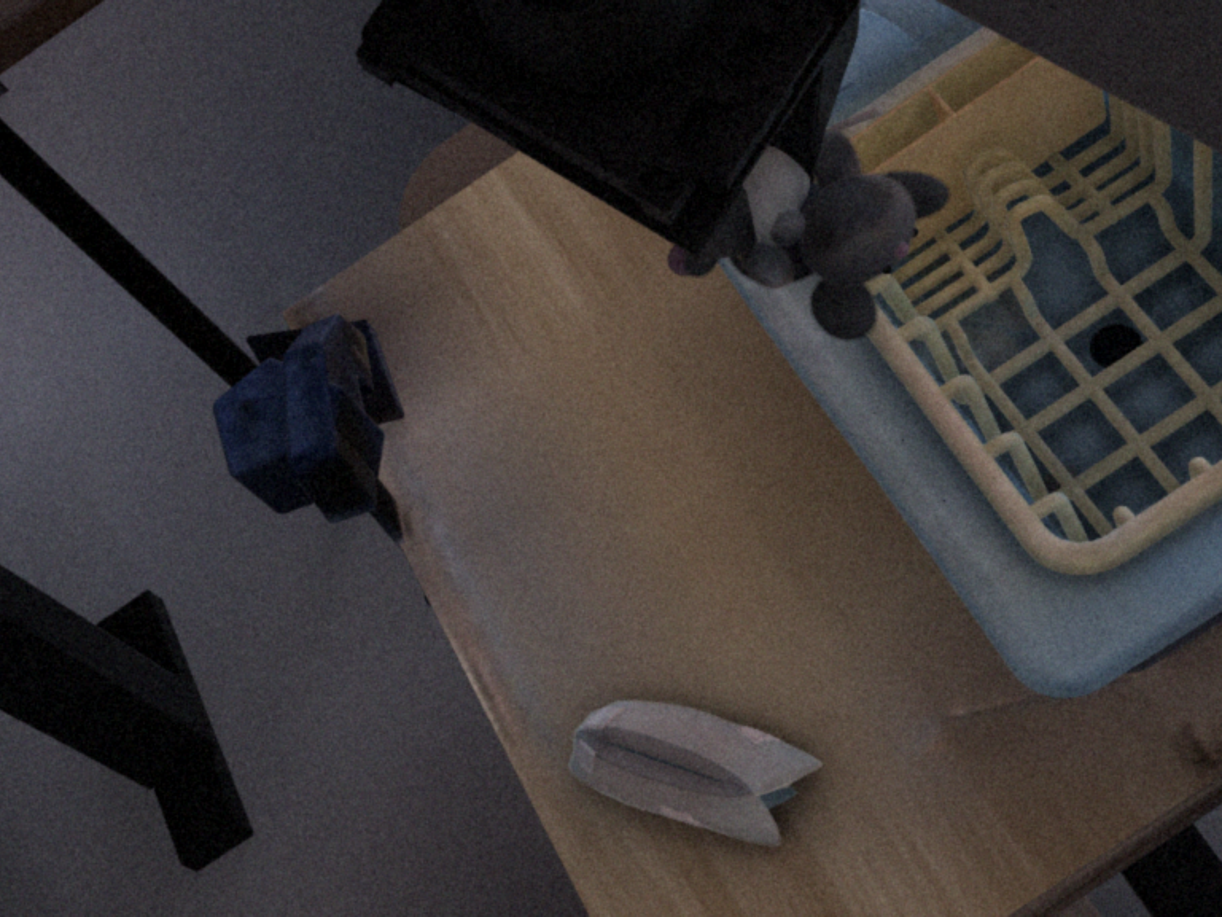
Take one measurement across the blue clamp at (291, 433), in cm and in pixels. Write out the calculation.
Actual size ≈ 6.1 cm
Opposite edges: (219, 434), (383, 432)
Apparent size = √((383 - 219)² + (434 - 432)²) = 164 px
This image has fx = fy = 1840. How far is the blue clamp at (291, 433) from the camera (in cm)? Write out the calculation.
Distance from the camera = focal length · actual size / apparent size = 1840 · 6.1 / 164 = 68.4 cm
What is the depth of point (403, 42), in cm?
43.8
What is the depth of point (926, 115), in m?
0.627
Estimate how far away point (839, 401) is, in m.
0.585
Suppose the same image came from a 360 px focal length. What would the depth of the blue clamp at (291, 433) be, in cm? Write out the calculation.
Distance from the camera = focal length · actual size / apparent size = 360 · 6.1 / 164 = 13.4 cm
